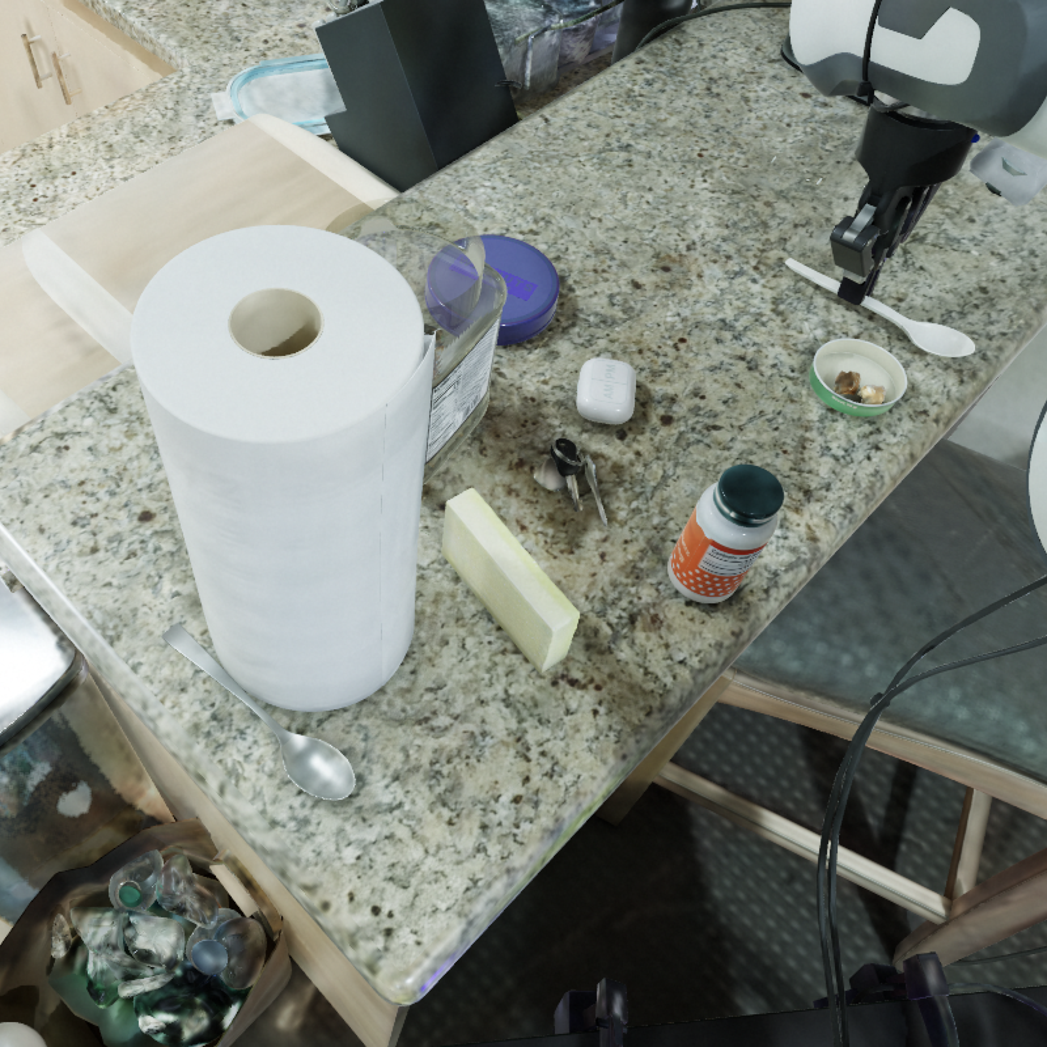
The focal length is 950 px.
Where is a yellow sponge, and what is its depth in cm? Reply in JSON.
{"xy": [471, 533], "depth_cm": 61.4}
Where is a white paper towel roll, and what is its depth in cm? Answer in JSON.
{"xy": [265, 384], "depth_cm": 39.9}
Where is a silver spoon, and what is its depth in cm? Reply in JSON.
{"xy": [310, 764], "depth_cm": 59.4}
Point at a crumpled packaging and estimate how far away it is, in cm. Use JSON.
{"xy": [159, 948], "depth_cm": 110.8}
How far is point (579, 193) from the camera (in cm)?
91.1
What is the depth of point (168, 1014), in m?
1.095
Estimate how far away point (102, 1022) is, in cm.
116.9
